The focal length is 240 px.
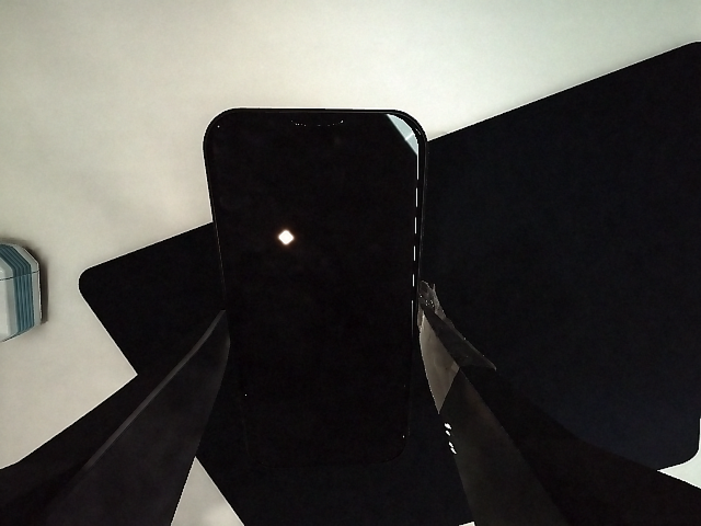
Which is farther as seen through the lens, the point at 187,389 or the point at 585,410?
the point at 585,410

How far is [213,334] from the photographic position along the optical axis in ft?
0.297

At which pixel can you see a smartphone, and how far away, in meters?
(347, 220), 0.093 meters

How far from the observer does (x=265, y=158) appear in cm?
8.7

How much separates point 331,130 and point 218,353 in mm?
93

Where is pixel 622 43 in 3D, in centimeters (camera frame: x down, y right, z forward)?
(-11.0, 13.7, 12.2)

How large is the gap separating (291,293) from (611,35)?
0.200 m

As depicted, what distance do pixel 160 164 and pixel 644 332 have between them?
0.317 m

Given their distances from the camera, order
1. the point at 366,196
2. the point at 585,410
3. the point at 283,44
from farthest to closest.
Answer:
the point at 585,410 > the point at 283,44 > the point at 366,196

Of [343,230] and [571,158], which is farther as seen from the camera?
[571,158]

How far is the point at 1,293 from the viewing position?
125 mm

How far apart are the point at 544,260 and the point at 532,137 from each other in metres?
0.071

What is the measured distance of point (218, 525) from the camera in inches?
7.94

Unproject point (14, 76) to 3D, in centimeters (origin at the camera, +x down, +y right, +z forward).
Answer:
(-9.0, -16.2, 11.7)

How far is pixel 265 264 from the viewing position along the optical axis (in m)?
0.096

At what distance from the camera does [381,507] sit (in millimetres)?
198

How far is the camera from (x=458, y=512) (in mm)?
203

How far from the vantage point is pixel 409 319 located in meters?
0.105
